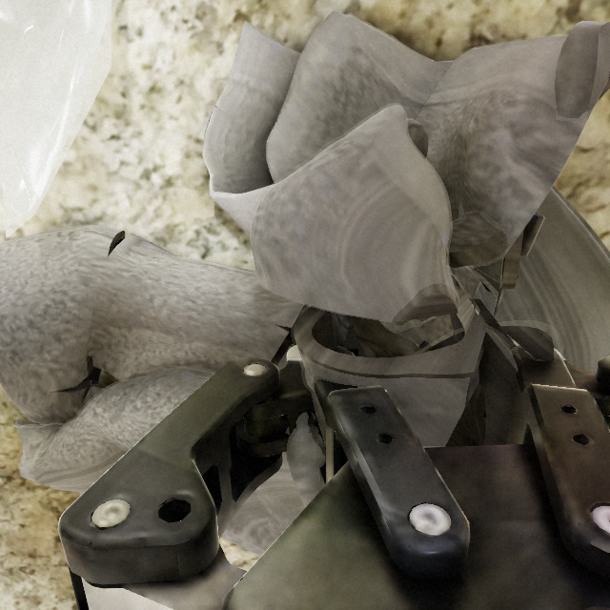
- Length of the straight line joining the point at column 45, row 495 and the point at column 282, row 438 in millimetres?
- 208 mm
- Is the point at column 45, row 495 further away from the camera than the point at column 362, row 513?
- Yes
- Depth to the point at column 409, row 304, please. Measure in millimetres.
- 104 mm
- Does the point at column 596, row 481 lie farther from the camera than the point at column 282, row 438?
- No
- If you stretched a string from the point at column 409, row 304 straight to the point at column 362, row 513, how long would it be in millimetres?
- 42 mm
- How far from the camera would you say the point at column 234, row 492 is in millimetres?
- 114 mm
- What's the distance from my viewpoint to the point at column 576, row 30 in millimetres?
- 101 mm
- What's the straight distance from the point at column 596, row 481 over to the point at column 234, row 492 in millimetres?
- 71 mm
